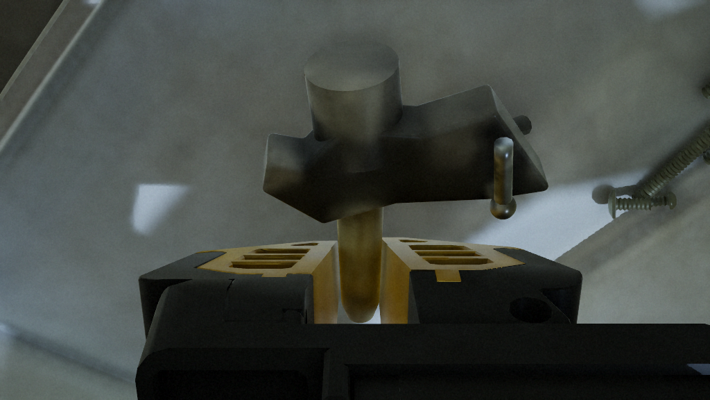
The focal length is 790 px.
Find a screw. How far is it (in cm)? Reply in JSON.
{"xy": [613, 207], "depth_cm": 21.1}
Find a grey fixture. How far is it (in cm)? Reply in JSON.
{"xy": [370, 143], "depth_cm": 13.6}
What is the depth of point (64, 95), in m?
0.195
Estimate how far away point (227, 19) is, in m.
0.181
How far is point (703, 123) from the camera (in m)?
0.201
